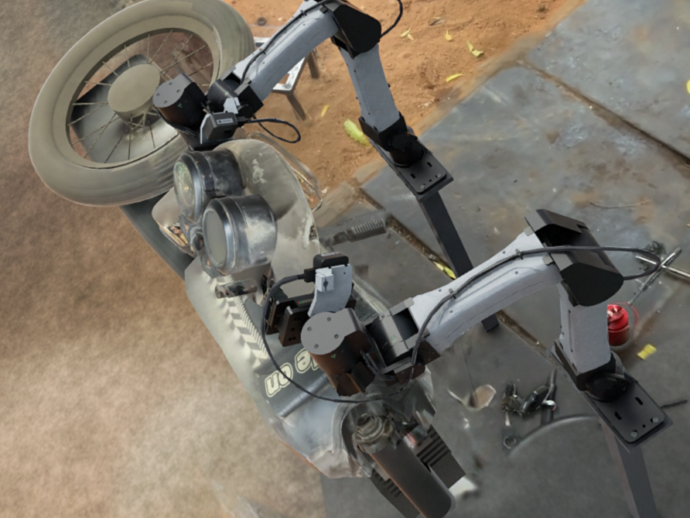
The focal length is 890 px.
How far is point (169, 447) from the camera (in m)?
2.584
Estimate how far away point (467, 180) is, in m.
2.688
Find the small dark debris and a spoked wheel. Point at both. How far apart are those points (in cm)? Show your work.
Small dark debris: at (519, 406), depth ≈ 222.5 cm
Spoked wheel: at (53, 114), depth ≈ 206.6 cm
Gap across the image ≈ 132.2 cm
Depth gap = 222.5 - 206.6 = 15.9 cm
Total distance = √(gap across the image² + depth gap²) = √(132.2² + 15.9²) = 133.2 cm
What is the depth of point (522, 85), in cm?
280.2
